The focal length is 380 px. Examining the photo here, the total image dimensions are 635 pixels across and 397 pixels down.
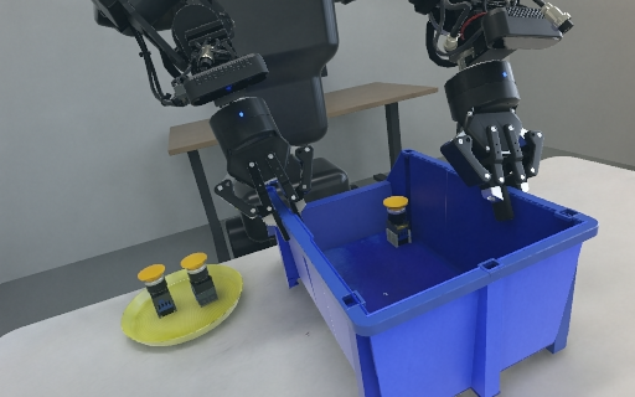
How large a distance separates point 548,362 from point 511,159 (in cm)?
22.5

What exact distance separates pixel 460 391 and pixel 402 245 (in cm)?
28.1

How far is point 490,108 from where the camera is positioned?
42.7 centimetres

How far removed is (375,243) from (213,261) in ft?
5.775

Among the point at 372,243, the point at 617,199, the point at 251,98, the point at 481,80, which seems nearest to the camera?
the point at 481,80

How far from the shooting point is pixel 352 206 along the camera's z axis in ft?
2.160

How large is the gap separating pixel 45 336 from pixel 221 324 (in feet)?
0.967

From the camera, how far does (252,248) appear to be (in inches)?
35.03

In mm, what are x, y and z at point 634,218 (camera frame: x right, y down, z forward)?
(528, 34, 630)

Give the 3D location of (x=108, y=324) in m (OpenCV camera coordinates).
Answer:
(-0.332, 0.200, 0.601)

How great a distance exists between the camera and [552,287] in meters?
0.360

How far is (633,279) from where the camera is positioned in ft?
1.645

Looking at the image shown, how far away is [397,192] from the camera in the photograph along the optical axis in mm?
660

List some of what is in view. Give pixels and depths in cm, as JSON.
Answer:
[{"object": "yellow button", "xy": [163, 299], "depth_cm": 57.9}]

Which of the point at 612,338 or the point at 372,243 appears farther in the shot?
the point at 372,243

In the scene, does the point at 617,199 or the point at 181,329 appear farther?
the point at 617,199

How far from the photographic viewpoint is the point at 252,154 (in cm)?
46.3

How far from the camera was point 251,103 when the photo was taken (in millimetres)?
447
